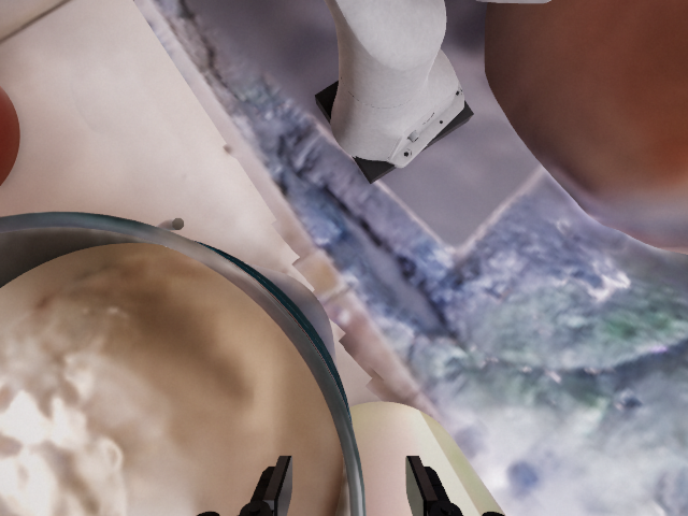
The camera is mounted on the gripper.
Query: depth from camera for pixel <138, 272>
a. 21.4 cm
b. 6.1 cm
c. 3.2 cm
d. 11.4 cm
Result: a
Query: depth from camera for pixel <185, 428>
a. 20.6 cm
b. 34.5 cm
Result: a
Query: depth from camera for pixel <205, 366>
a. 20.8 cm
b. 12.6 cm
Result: a
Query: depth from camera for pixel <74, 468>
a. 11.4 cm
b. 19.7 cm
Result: b
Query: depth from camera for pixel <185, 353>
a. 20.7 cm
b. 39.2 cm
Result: a
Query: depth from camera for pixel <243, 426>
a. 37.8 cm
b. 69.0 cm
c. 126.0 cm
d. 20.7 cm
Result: d
